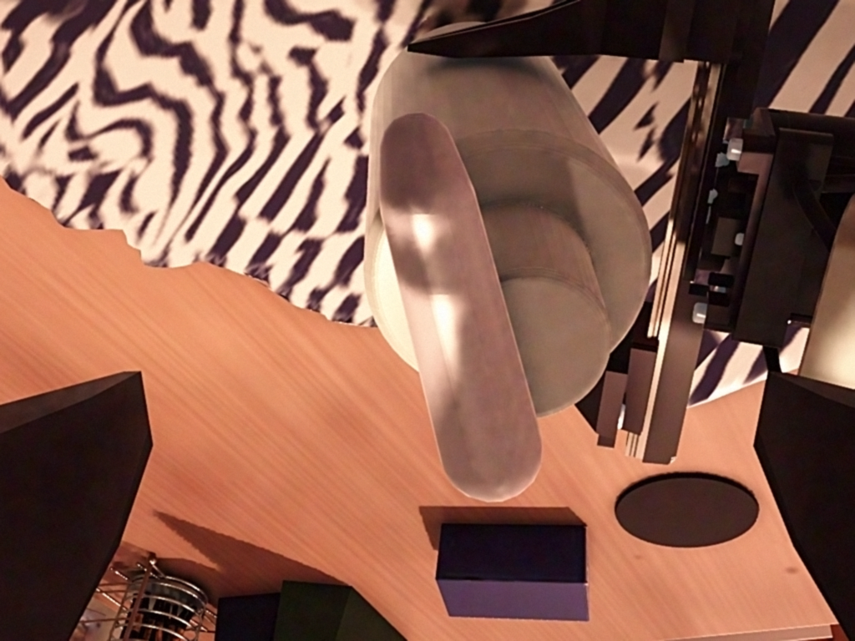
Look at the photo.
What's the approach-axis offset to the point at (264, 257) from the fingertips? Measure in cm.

32.0 centimeters

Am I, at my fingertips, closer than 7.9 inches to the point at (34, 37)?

nope

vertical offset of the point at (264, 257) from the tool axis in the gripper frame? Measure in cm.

down by 11.7 centimeters

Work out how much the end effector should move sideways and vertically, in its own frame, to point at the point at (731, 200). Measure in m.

right by 0.077 meters / down by 0.025 meters

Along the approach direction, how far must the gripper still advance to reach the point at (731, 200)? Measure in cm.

13.9 centimeters

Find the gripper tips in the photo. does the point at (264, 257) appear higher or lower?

higher

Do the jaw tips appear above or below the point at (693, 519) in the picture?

above

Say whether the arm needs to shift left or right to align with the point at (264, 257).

left

